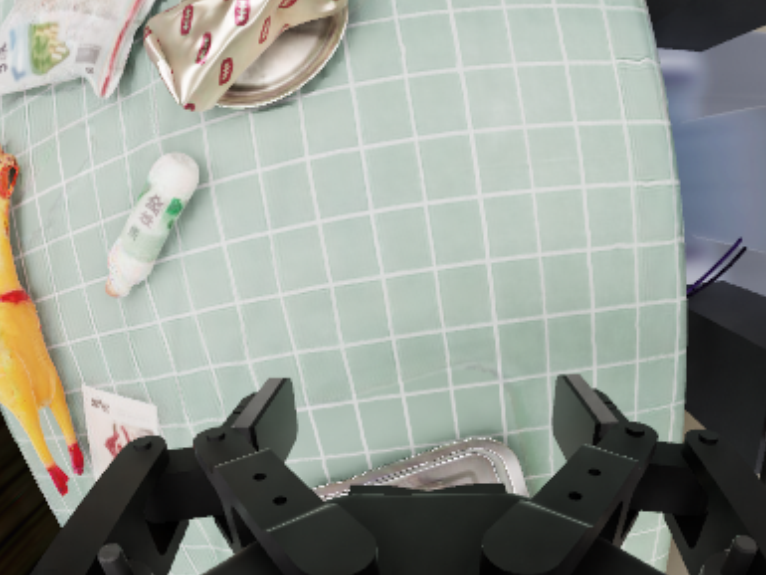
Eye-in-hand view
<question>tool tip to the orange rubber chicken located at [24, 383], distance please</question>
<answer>Roughly 36.5 centimeters</answer>
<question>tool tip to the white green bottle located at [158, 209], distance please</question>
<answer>Roughly 25.8 centimeters</answer>
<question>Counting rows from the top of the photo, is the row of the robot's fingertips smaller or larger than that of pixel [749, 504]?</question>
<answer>Smaller</answer>
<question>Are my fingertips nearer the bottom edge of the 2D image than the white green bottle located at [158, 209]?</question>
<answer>Yes</answer>
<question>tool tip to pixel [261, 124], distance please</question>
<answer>Roughly 26.0 centimeters</answer>
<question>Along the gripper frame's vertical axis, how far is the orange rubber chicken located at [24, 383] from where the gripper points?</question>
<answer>Down 5.4 centimeters</answer>
